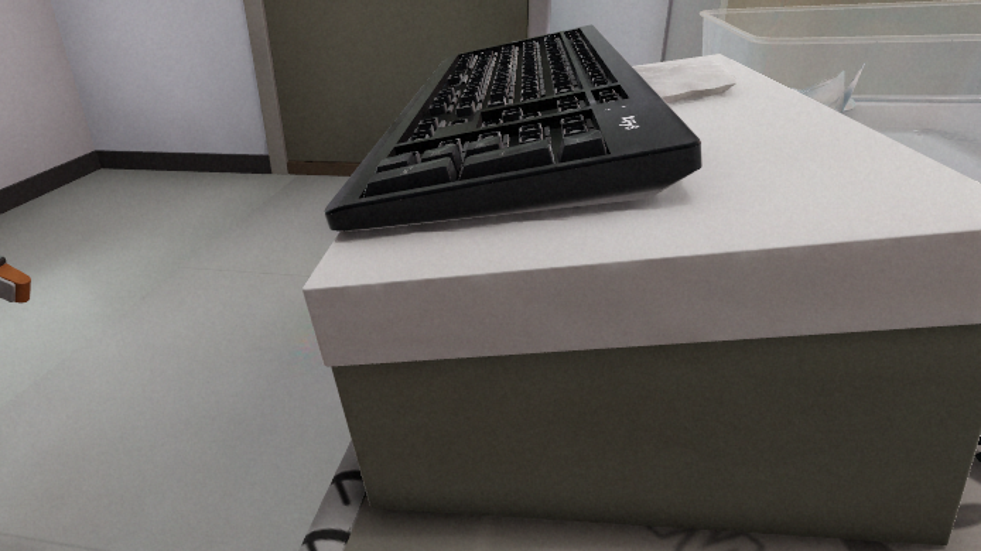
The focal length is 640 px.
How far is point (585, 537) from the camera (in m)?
0.248
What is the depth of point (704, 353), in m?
0.211
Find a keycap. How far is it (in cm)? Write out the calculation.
Location: (403, 178)
Edge pixels: (366, 186), (454, 168)
Apparent size = √((454 − 366)² + (186 − 168)²) = 90 px
True size ≈ 3.5 cm
Distance = focal length × true size ÷ apparent size = 640 × 3.5 ÷ 90 = 24.9 cm
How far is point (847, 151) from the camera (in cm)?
25.1
